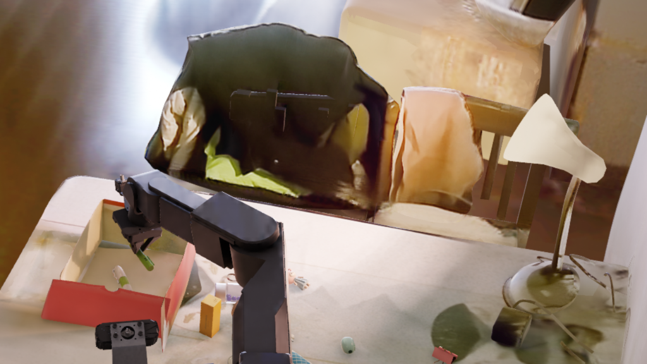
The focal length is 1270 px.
Input: What depth does the camera see the beige desk lamp at pixel [536, 144] at? Round it.
Output: about 2.4 m
Input: What depth does the camera see the dark rectangular block at pixel [517, 327] at? Round it.
Output: about 2.5 m
Input: What depth does the camera see the small yellow carton at pixel [206, 325] at? Round it.
Output: about 2.4 m
